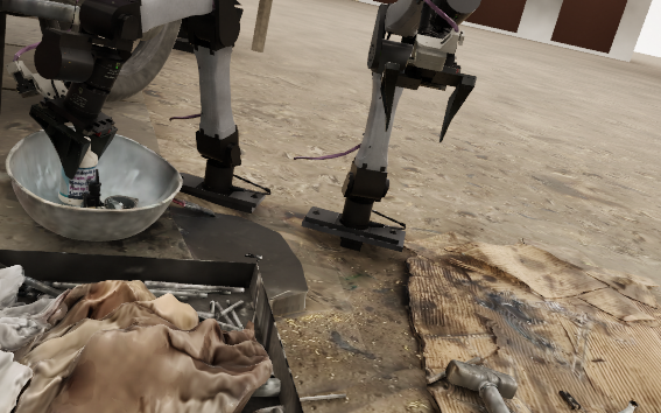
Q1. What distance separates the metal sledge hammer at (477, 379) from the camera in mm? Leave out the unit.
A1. 881

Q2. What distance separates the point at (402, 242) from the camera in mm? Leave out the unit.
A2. 1320

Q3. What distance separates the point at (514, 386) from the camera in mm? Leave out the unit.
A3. 890

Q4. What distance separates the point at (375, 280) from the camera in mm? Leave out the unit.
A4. 1240

